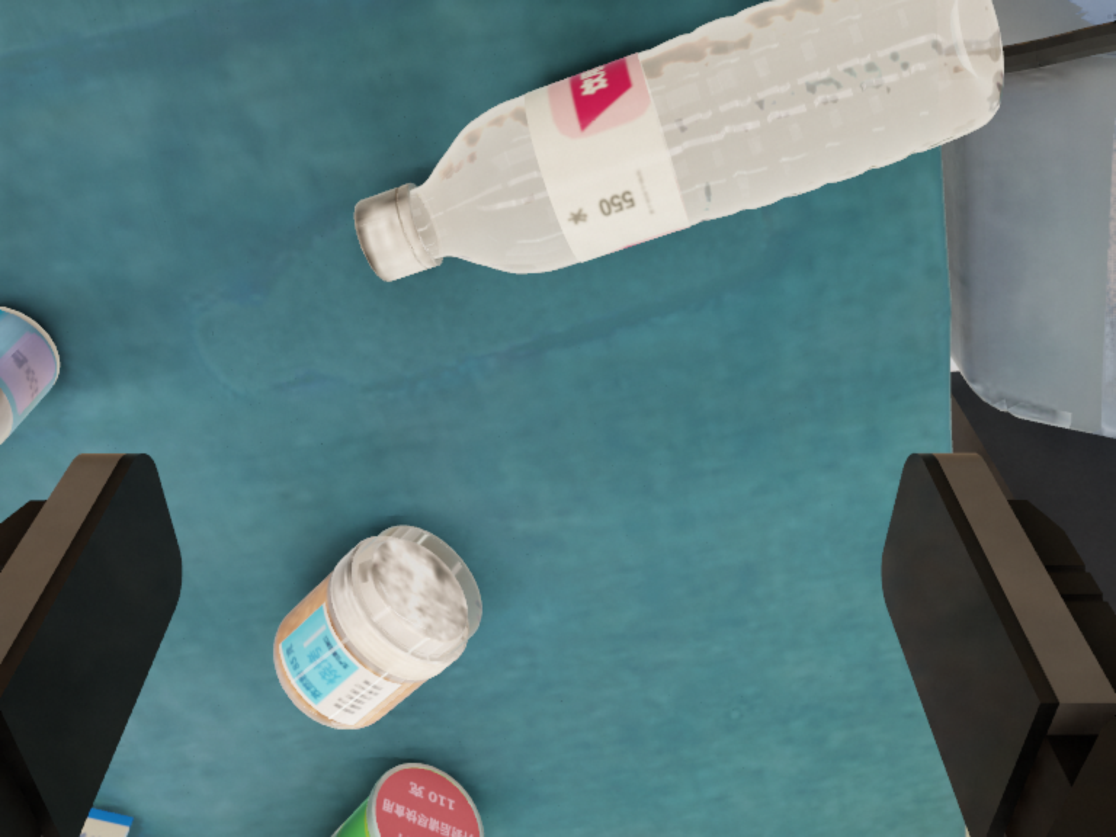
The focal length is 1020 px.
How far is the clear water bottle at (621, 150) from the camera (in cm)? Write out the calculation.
Physical size ≈ 19.9 cm
Edges: (414, 218), (998, 27)
Size in pixels = √((998 − 414)² + (218 − 27)²) = 614 px
Depth = focal length × physical size / size in pixels = 1020 × 19.9 / 614 = 33.1 cm
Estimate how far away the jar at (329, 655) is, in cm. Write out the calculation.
Physical size ≈ 6.6 cm
Edges: (290, 611), (383, 716)
Size in pixels = √((383 − 290)² + (716 − 611)²) = 140 px
Depth = focal length × physical size / size in pixels = 1020 × 6.6 / 140 = 48.1 cm
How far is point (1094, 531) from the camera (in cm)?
67.5
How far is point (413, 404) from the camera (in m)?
0.46
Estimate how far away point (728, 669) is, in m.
0.56
